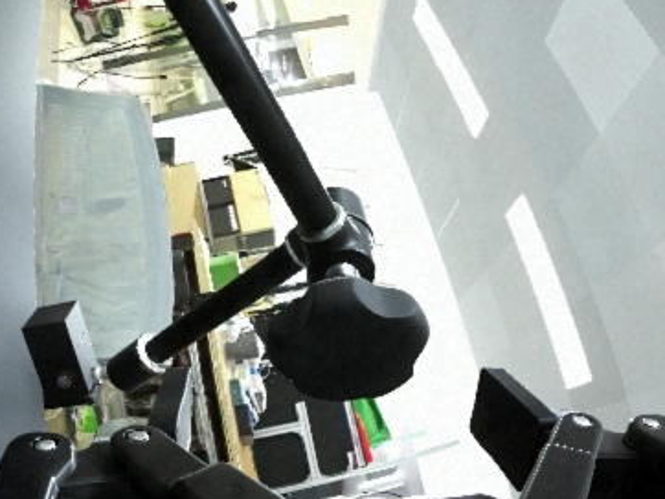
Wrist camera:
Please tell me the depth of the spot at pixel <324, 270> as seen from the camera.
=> 0.273 meters
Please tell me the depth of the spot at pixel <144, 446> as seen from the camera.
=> 0.097 meters
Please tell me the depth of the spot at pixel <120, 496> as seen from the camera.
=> 0.095 meters
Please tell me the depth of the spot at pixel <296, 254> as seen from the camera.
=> 0.308 meters
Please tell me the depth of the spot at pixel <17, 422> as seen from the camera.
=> 0.301 meters
